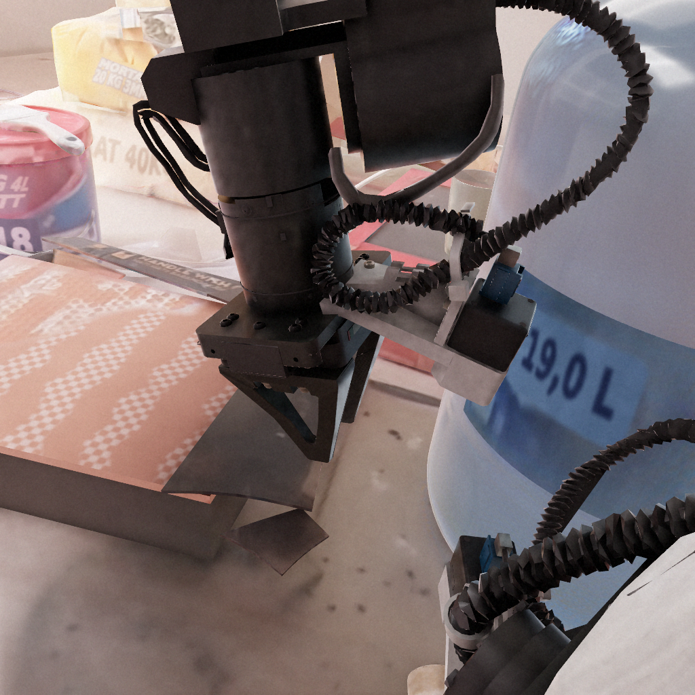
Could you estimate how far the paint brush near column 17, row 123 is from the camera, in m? about 0.668 meters
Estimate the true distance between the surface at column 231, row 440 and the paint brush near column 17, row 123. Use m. about 0.512 meters
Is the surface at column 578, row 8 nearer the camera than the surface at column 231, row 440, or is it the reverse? the surface at column 578, row 8
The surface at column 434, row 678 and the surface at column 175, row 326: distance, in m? about 0.383 meters
